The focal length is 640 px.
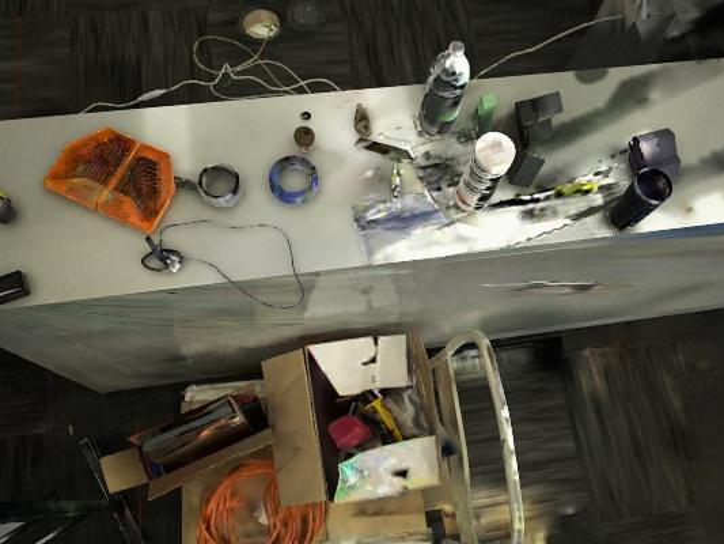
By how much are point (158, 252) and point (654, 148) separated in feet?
3.812

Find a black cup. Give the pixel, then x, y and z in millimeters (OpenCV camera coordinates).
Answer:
[640,196], at (595, -161, 1357)

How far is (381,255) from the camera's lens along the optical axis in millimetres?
1435

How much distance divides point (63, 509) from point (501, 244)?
1296 millimetres

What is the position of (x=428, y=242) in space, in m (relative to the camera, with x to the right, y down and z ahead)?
(0.152, -0.067, 1.450)

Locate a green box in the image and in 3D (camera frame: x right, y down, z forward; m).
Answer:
(485, 123), at (0.296, -0.356, 1.526)

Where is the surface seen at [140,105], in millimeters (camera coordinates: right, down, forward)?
(-943, -710, 2733)

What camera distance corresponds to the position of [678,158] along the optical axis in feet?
5.014

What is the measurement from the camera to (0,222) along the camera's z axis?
1.394 metres

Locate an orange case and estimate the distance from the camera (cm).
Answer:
(99,184), 143.0 cm

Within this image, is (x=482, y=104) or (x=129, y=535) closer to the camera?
(x=482, y=104)

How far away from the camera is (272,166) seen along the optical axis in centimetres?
146.4

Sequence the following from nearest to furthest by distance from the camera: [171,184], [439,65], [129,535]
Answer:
[439,65], [171,184], [129,535]

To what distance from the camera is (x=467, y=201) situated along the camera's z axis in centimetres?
144.8

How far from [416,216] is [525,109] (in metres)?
0.367

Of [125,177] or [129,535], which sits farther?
[129,535]

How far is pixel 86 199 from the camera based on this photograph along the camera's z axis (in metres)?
1.416

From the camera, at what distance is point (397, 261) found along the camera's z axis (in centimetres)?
143.3

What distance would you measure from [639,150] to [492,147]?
0.440 metres

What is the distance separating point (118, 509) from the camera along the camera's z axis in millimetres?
2101
